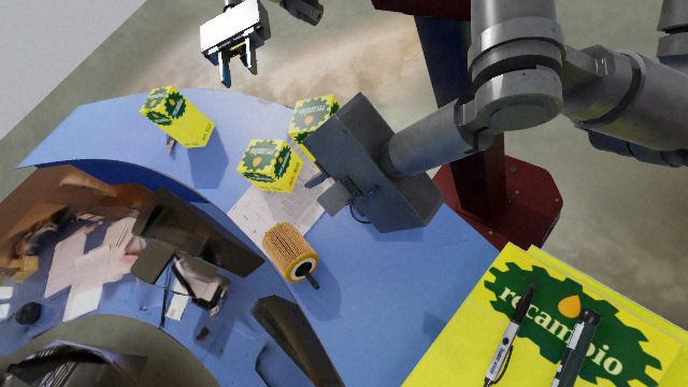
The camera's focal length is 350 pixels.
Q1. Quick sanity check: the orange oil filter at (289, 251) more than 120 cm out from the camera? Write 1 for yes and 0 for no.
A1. 0

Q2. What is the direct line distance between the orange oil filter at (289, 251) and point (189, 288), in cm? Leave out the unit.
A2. 73.1

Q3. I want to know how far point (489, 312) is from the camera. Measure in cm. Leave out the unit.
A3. 38.7

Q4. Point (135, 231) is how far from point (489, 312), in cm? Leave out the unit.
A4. 115.9

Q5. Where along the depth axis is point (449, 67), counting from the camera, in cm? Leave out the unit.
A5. 79.0

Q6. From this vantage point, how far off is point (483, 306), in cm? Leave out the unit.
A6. 39.3

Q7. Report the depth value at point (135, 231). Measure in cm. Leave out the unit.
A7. 116.1

